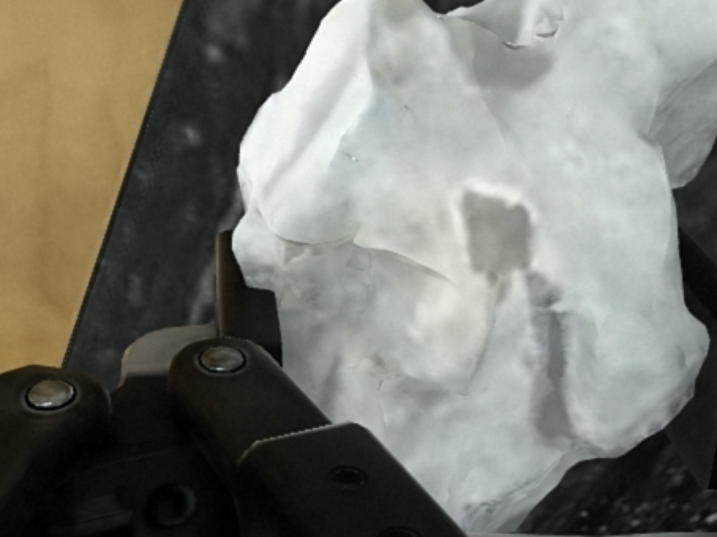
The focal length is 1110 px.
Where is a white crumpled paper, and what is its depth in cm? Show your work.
Pixel: (476, 349)
Edges: (240, 145), (677, 227)
Span in pixels = sqrt((677 - 240)^2 + (227 - 145)^2) = 445 px
Real span: about 5.1 cm
Depth = focal length * real span / span in pixels = 1110 * 5.1 / 445 = 12.7 cm
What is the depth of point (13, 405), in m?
0.114
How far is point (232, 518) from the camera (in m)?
0.124
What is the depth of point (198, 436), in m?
0.113
